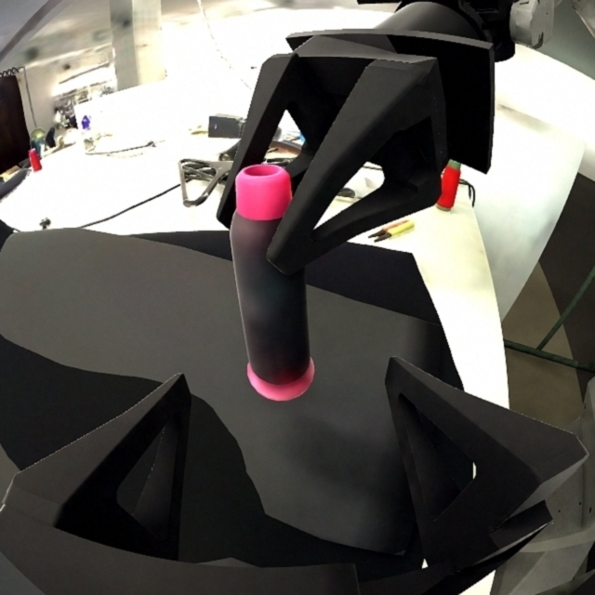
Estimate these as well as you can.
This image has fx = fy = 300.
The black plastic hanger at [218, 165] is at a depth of 25.2 in.
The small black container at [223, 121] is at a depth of 37.5 in.
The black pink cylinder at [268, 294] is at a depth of 4.5 in.
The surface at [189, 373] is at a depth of 9.3 in.
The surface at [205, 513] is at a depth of 6.2 in.
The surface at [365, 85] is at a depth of 2.9 in.
